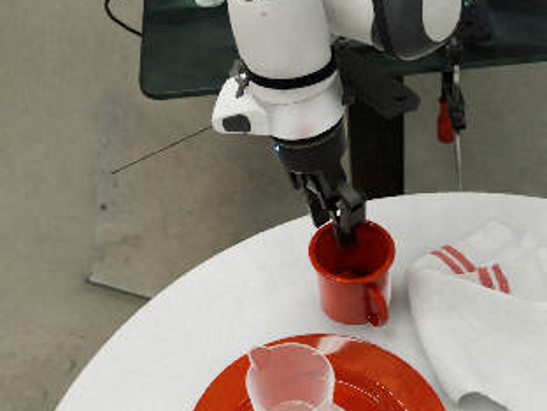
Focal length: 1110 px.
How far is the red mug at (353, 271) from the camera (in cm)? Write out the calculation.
Physical size ~ 8.2 cm
Endpoints: (313, 267), (390, 275)
Size in pixels = sqrt((390 - 313)**2 + (275 - 267)**2) = 77 px
Depth = focal length * physical size / size in pixels = 1110 * 8.2 / 77 = 118.2 cm
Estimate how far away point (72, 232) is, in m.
2.358
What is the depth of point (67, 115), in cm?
265.6
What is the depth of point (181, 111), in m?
2.627
